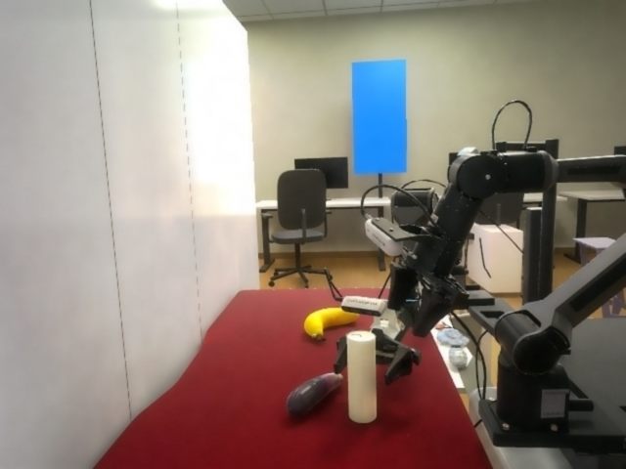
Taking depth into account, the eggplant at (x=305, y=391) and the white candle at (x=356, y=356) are 12.5cm apart.
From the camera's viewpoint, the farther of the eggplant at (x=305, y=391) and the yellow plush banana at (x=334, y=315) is the yellow plush banana.
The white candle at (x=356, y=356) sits 78.3cm from the camera.
